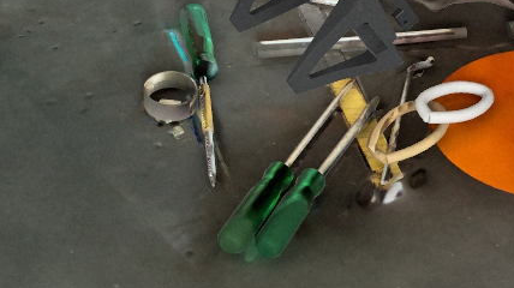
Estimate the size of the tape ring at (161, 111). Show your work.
Real span: about 4.6 cm
Edge pixels: (144, 97), (198, 97)
Span in pixels = 198 - 144 = 54 px
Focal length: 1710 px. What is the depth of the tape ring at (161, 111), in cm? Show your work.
Distance from the camera = focal length * real span / span in pixels = 1710 * 4.6 / 54 = 145.7 cm
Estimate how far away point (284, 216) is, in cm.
135.6
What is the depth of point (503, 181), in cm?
139.9
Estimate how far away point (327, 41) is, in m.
1.178
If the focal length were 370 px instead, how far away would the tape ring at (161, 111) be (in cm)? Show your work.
Distance from the camera = focal length * real span / span in pixels = 370 * 4.6 / 54 = 31.5 cm
